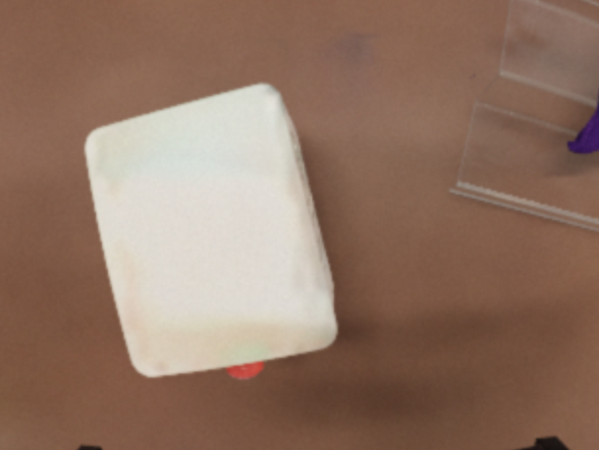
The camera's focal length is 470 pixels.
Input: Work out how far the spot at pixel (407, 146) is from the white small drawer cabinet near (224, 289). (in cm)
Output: The distance of the spot at pixel (407, 146) from the white small drawer cabinet near (224, 289) is about 23.2 cm.
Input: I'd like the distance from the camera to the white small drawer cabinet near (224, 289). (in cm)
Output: Measured from the camera, the white small drawer cabinet near (224, 289) is 28.6 cm away.
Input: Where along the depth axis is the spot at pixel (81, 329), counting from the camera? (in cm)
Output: The spot at pixel (81, 329) sits 45.6 cm from the camera.
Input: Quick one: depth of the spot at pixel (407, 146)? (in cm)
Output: From where the picture was taken, the spot at pixel (407, 146) is about 42.8 cm away.
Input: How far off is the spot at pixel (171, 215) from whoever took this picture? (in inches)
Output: The distance between the lens and the spot at pixel (171, 215) is 11.3 in.
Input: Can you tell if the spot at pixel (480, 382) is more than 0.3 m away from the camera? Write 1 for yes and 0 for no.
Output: 1
